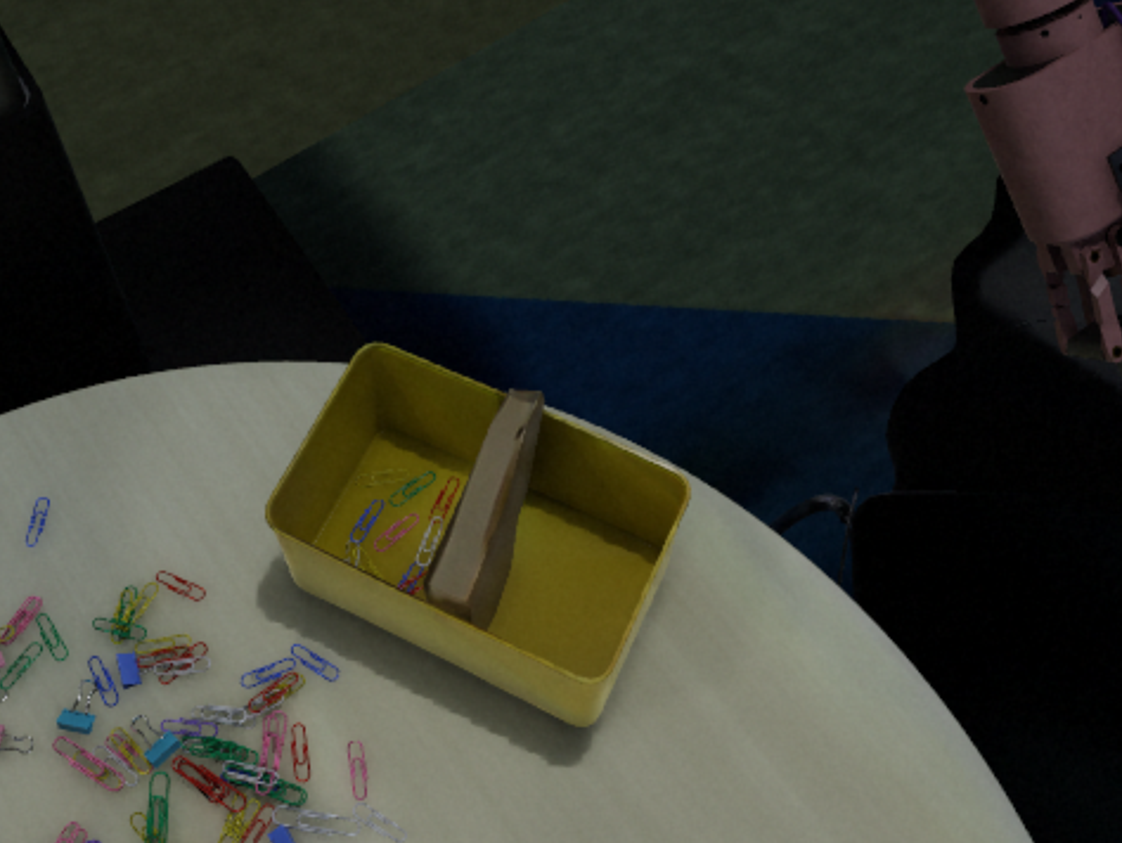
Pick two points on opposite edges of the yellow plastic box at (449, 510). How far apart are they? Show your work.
True size ≈ 21.4 cm
Opposite edges: (305, 438), (648, 609)
Apparent size = √((648 - 305)² + (609 - 438)²) = 383 px
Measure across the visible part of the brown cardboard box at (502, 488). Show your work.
True size ≈ 12.9 cm
Opposite edges: (453, 613), (541, 391)
Apparent size = √((541 - 453)² + (613 - 391)²) = 239 px
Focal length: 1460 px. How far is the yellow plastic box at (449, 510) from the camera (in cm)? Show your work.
Depth = focal length × true size / apparent size = 1460 × 21.4 / 383 = 81.6 cm
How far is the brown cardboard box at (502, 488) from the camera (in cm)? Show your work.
Depth = focal length × true size / apparent size = 1460 × 12.9 / 239 = 78.8 cm
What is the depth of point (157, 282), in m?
1.505
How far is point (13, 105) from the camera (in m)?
0.877
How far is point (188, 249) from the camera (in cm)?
152.4
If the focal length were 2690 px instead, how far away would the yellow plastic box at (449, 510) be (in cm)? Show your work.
Depth = focal length × true size / apparent size = 2690 × 21.4 / 383 = 150.3 cm
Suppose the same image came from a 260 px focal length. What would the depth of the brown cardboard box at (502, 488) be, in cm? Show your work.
Depth = focal length × true size / apparent size = 260 × 12.9 / 239 = 14.0 cm
